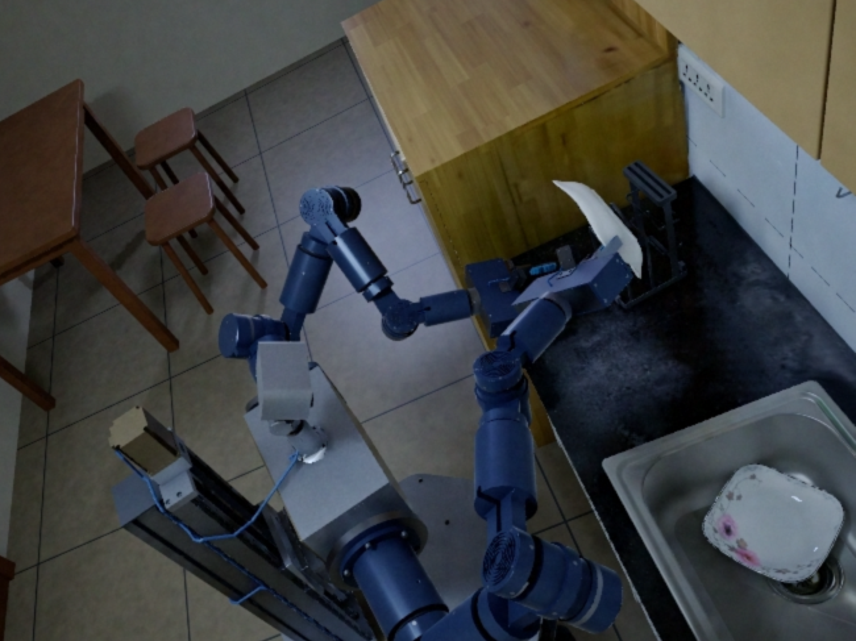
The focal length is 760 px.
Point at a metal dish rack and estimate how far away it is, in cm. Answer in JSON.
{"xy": [652, 184], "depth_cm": 132.8}
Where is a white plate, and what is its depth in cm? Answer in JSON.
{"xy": [610, 223], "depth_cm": 114.1}
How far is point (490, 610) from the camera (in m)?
0.86
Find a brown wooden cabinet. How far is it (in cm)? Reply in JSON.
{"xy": [422, 187], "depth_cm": 147.4}
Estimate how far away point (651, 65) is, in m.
1.38
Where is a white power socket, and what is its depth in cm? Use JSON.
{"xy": [705, 86], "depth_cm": 133.7}
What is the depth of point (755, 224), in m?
1.40
